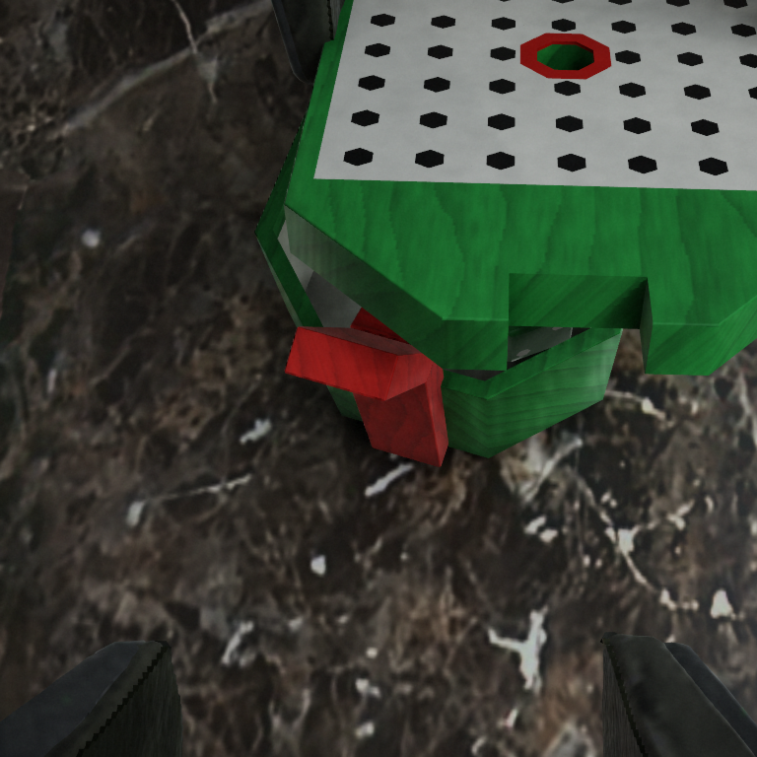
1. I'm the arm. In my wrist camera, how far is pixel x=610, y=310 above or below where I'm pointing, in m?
0.020 m up
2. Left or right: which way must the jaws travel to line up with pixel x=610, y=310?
right
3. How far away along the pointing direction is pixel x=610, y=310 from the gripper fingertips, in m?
0.040 m
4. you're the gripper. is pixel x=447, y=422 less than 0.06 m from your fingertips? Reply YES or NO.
NO
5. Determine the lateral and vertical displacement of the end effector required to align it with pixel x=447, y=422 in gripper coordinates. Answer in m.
0.001 m left / 0.028 m down
